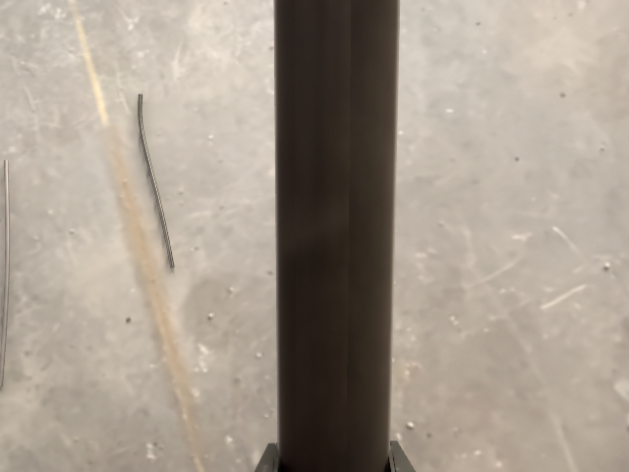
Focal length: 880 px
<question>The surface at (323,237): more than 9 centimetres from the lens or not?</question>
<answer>yes</answer>
